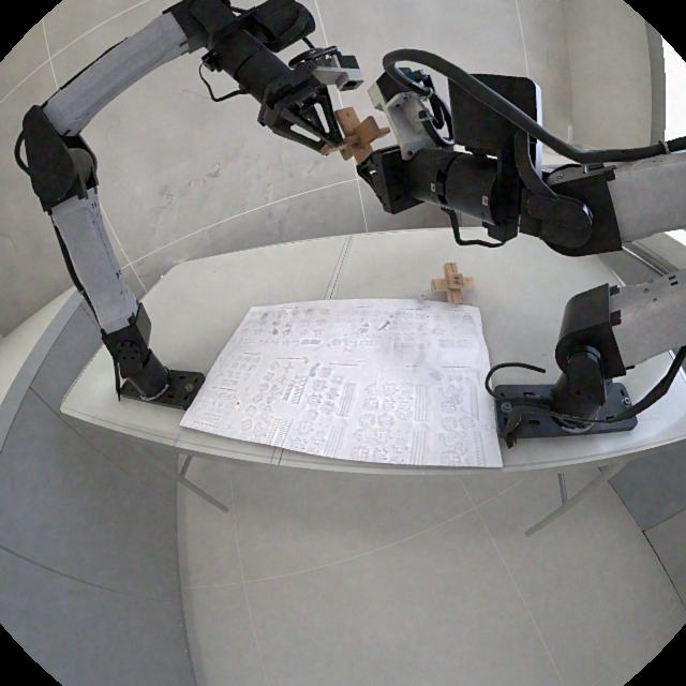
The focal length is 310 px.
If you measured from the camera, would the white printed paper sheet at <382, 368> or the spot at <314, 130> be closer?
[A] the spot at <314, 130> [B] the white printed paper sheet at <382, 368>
A
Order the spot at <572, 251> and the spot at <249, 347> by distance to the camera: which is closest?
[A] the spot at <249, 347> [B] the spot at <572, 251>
B
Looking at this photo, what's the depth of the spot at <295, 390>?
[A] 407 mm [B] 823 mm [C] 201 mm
A
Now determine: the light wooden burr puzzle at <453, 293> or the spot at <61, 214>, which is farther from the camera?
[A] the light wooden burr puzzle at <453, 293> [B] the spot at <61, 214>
A
